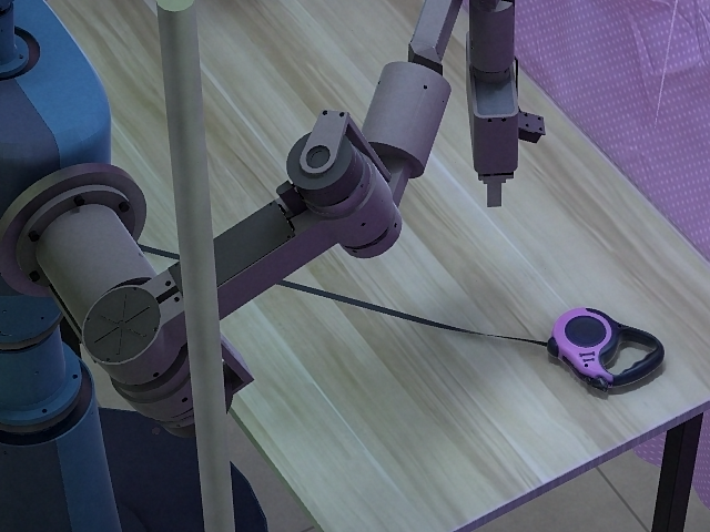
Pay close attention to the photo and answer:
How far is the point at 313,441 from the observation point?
2.676 meters

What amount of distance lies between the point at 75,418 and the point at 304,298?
311 mm

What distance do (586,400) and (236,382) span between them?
53.2 cm

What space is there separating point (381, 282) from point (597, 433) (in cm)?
33.5

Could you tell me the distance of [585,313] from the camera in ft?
9.060

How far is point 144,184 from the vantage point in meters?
2.944

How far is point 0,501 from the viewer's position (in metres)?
2.896

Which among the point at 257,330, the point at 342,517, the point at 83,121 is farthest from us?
the point at 257,330

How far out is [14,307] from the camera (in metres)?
2.619

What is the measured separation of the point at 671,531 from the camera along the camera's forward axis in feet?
9.937

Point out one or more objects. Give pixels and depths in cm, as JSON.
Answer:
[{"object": "pink retractable leash", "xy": [591, 338], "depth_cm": 273.5}]

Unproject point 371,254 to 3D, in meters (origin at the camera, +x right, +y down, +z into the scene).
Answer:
(0.015, -0.011, 2.258)

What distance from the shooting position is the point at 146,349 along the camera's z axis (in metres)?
2.198

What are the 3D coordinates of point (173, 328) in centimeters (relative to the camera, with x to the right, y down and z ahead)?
(-17.0, 5.9, 221.6)

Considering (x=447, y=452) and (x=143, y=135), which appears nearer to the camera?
(x=447, y=452)

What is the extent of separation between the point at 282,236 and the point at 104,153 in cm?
30.1

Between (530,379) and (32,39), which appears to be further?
(530,379)

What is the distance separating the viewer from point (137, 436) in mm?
3277
